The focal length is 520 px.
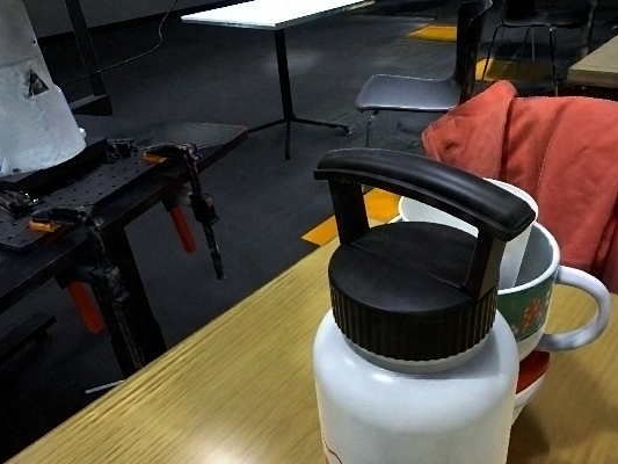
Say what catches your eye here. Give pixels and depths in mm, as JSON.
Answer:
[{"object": "chair", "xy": [465, 77], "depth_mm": 1843}]

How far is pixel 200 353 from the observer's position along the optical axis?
0.530 m

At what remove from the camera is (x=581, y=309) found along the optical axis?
1.725 feet

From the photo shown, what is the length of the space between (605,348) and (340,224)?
38.2 centimetres

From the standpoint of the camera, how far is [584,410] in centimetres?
42.1

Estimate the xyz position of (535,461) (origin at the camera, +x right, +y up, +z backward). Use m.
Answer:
(0.170, -0.172, -0.387)

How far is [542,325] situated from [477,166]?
2.044 ft

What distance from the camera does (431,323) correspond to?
7.20 inches

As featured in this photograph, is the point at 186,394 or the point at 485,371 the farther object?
the point at 186,394

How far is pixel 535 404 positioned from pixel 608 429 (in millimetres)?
54

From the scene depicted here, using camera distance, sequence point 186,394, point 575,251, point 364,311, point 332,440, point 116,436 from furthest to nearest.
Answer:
point 575,251, point 186,394, point 116,436, point 332,440, point 364,311

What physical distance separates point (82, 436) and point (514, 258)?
0.385 metres

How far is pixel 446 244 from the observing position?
214 millimetres

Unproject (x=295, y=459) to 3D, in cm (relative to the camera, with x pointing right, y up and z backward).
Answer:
(-1.1, -18.0, -41.0)

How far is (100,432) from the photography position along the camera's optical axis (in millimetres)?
455

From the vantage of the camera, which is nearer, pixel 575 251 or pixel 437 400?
pixel 437 400

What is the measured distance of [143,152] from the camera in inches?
33.66

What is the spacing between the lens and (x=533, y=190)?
86.3 centimetres
